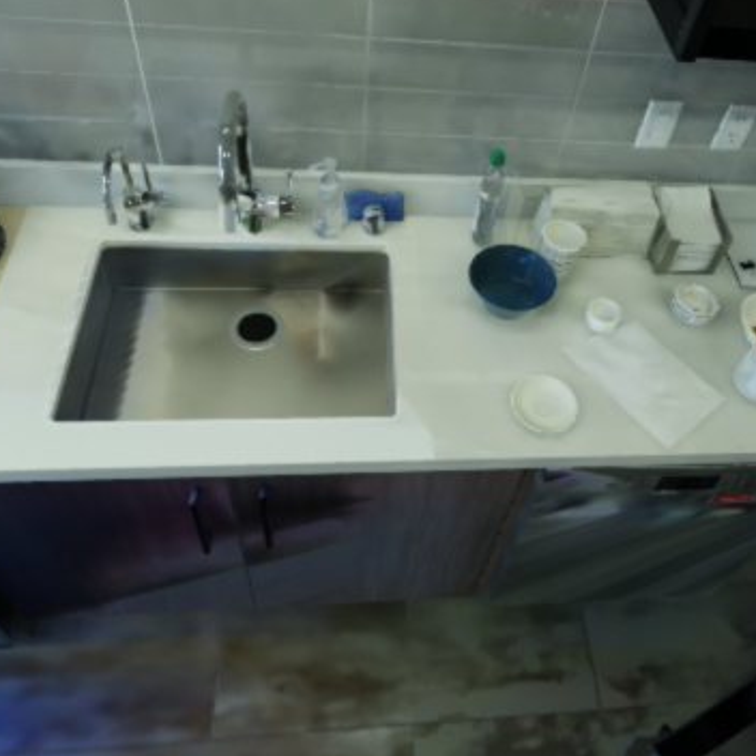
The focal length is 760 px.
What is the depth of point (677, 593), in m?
1.94
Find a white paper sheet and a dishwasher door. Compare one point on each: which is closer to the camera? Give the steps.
White paper sheet: pixel (615, 370), depth: about 144.6 cm
Dishwasher door: pixel (587, 550), depth: about 165.5 cm
Comparison: 144.6 < 165.5
Closer to the camera: white paper sheet
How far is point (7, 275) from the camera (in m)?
1.41
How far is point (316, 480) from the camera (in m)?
1.33
